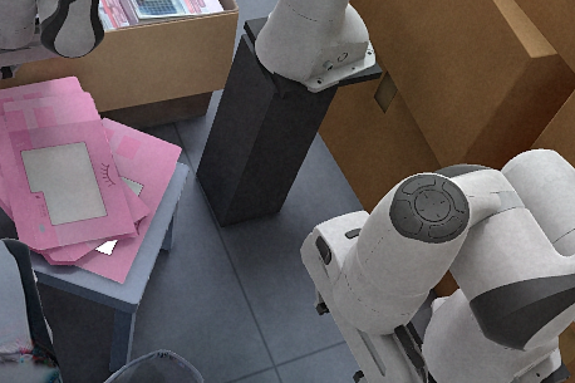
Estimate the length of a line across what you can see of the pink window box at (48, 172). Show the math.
Physical size ≈ 18.6 cm
Edges: (5, 183), (111, 157)
Size in the image = √((111 − 5)² + (183 − 157)²) = 109 px
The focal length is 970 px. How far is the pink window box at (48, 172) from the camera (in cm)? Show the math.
Distance from the camera = focal length × physical size / size in the image = 970 × 18.6 / 109 = 165.5 cm
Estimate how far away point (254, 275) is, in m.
1.977
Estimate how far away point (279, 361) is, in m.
1.875
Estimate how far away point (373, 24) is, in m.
1.954
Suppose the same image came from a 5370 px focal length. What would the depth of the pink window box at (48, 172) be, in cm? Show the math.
Distance from the camera = focal length × physical size / size in the image = 5370 × 18.6 / 109 = 916.3 cm
